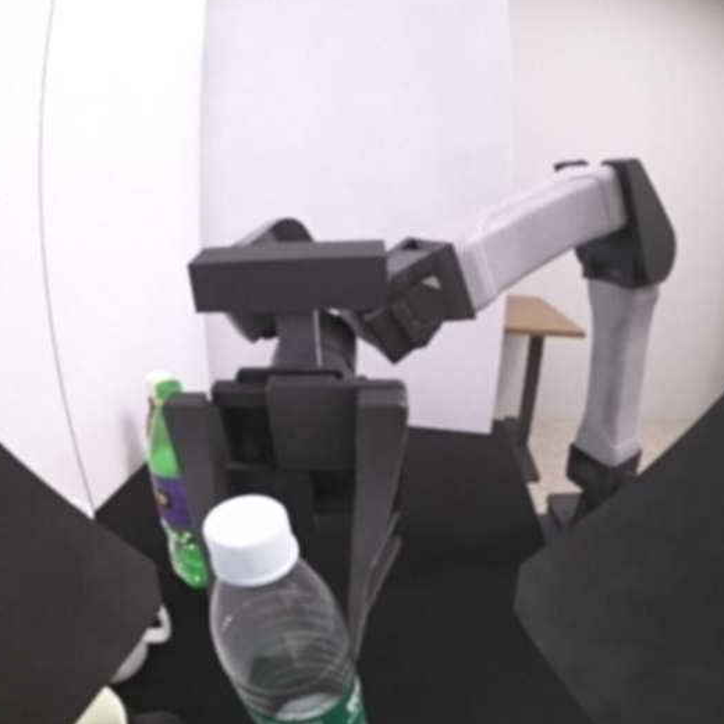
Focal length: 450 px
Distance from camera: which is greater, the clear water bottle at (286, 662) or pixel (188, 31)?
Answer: Pixel (188, 31)
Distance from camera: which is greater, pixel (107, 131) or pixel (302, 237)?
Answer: Pixel (107, 131)
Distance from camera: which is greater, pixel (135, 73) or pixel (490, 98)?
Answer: Pixel (490, 98)
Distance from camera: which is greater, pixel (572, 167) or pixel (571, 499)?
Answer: Pixel (571, 499)
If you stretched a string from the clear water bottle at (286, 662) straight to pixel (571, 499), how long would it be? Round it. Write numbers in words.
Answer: Fifty-seven centimetres
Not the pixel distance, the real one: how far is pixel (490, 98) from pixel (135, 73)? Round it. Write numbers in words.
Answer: Fifty-seven centimetres
